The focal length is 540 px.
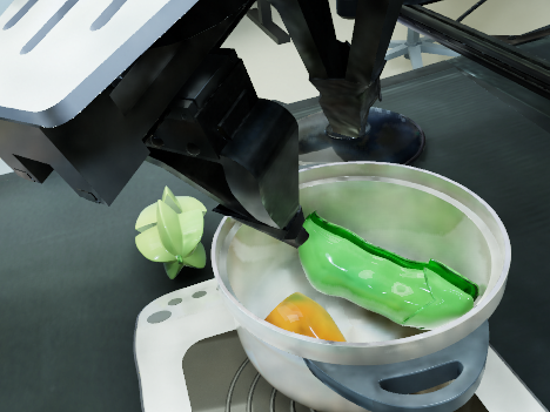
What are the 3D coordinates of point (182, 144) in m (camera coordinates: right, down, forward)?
(-0.022, -0.014, 0.125)

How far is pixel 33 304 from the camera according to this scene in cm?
34.2

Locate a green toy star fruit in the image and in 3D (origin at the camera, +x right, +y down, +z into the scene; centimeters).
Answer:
(175, 247), at (-6.1, 2.5, 32.4)

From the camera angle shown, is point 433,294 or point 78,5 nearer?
point 78,5

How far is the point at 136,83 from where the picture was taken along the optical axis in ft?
0.351

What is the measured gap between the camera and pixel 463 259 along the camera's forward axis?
0.829 feet

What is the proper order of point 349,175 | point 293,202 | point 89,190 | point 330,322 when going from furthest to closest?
point 349,175, point 330,322, point 293,202, point 89,190

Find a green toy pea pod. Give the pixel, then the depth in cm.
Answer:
(351,281), 25.2 cm

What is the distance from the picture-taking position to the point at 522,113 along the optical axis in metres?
0.476

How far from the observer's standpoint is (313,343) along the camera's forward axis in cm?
18.2

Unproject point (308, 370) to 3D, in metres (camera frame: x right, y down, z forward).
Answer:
(0.012, 0.061, 0.200)

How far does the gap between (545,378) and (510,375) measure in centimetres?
4.7

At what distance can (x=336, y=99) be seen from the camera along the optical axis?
207mm

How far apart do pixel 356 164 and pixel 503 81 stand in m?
0.321

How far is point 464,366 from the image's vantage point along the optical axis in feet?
0.592

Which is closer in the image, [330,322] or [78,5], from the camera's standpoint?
[78,5]

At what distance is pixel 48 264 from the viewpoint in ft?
1.232

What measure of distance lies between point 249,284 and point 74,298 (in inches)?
5.62

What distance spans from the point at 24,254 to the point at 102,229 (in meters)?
0.062
